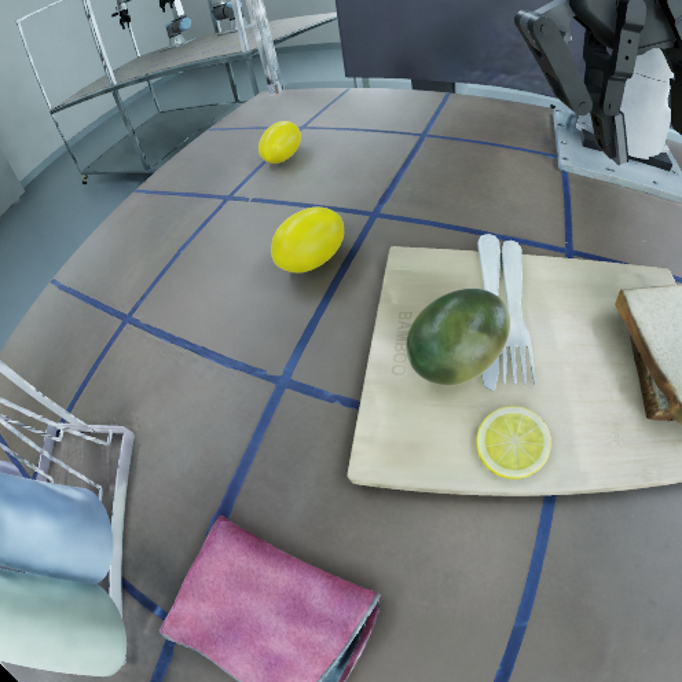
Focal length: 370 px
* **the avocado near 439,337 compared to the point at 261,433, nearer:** avocado near 439,337
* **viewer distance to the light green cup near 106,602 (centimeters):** 18
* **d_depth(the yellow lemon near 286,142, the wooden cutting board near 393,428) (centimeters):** 24
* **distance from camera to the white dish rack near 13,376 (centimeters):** 23
